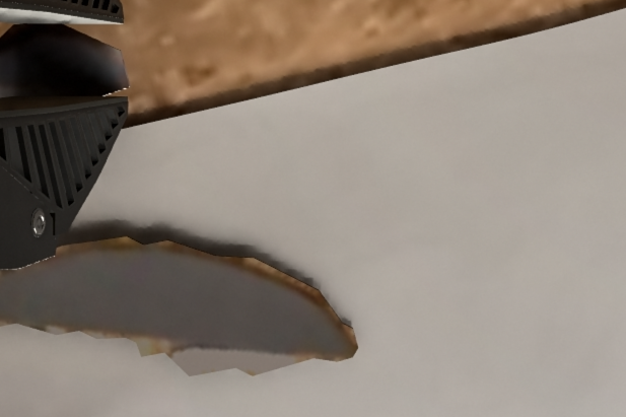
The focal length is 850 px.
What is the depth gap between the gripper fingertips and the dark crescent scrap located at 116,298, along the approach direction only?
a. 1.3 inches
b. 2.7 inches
a
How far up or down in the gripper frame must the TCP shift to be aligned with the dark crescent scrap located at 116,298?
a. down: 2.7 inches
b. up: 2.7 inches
a
